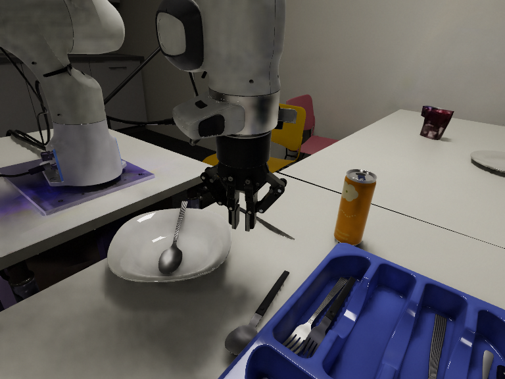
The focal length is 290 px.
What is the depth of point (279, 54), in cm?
32.4
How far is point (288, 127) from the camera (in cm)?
182.9
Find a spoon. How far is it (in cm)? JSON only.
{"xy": [239, 339], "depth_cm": 39.9}
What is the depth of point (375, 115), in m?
2.12
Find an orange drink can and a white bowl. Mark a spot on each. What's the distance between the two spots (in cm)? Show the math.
Orange drink can: at (356, 195), depth ≈ 54.8 cm
White bowl: at (157, 229), depth ≈ 59.6 cm
Gap across the image ≈ 39.4 cm
Depth gap = 59.6 − 54.8 = 4.8 cm
Total distance = √(gap across the image² + depth gap²) = √(39.4² + 4.8²) = 39.7 cm
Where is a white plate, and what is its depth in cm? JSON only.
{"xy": [490, 160], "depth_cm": 109.0}
